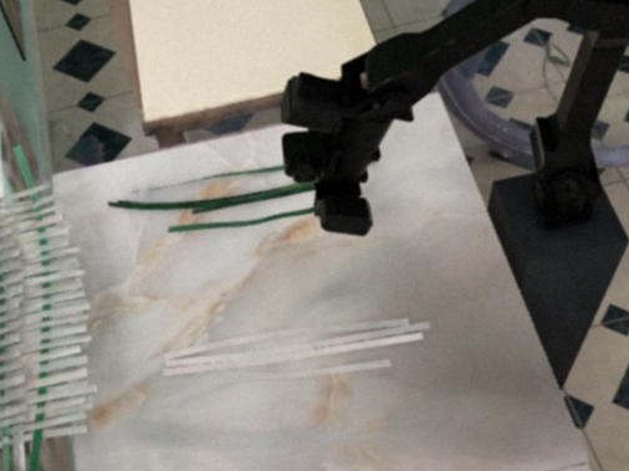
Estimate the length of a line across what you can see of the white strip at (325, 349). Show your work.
Physical size ≈ 33.7 cm
Endpoints: (162, 373), (422, 336)
Size in the image = √((422 − 162)² + (373 − 336)²) = 263 px
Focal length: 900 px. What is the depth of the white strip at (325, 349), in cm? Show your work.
Distance from the camera = focal length × physical size / size in the image = 900 × 33.7 / 263 = 115.3 cm
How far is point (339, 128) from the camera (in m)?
1.079
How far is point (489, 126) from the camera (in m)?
1.877
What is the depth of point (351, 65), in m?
1.044
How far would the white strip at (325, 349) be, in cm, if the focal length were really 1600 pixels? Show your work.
Distance from the camera = focal length × physical size / size in the image = 1600 × 33.7 / 263 = 205.0 cm
